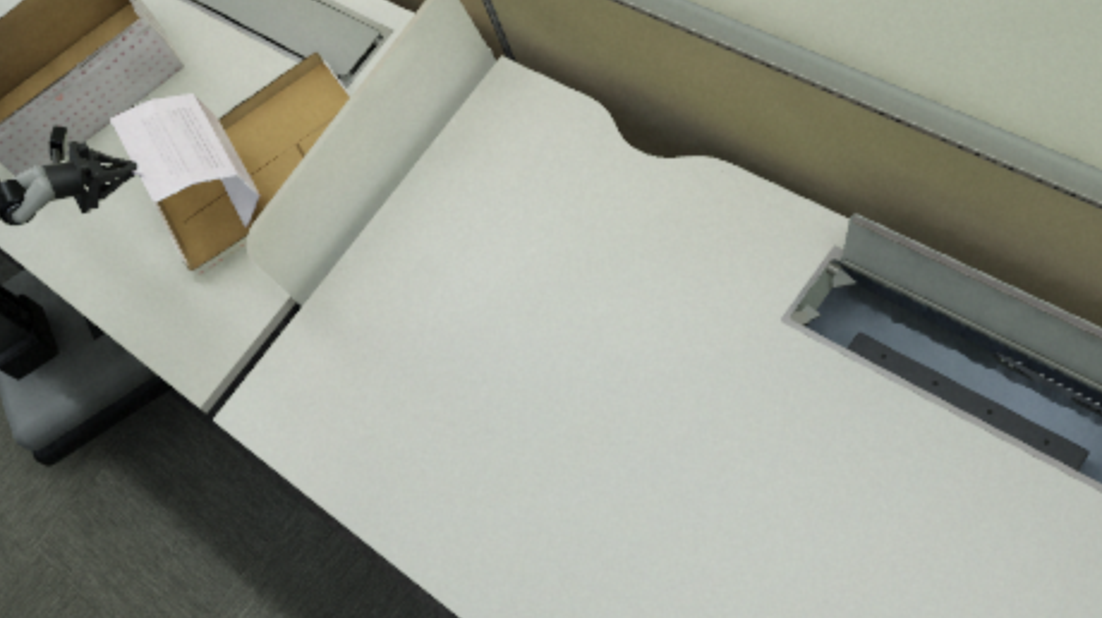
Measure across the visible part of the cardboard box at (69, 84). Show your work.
Physical size ≈ 29.5 cm
Edge pixels: (12, 8), (102, 128)
Apparent size = √((102 - 12)² + (128 - 8)²) = 150 px
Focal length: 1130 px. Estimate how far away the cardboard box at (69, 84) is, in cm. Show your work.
Depth = focal length × physical size / apparent size = 1130 × 29.5 / 150 = 222.2 cm
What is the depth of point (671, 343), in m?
1.662
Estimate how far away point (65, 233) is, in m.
2.131
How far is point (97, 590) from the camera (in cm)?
268.5
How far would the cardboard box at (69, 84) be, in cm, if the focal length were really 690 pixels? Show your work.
Depth = focal length × physical size / apparent size = 690 × 29.5 / 150 = 135.7 cm
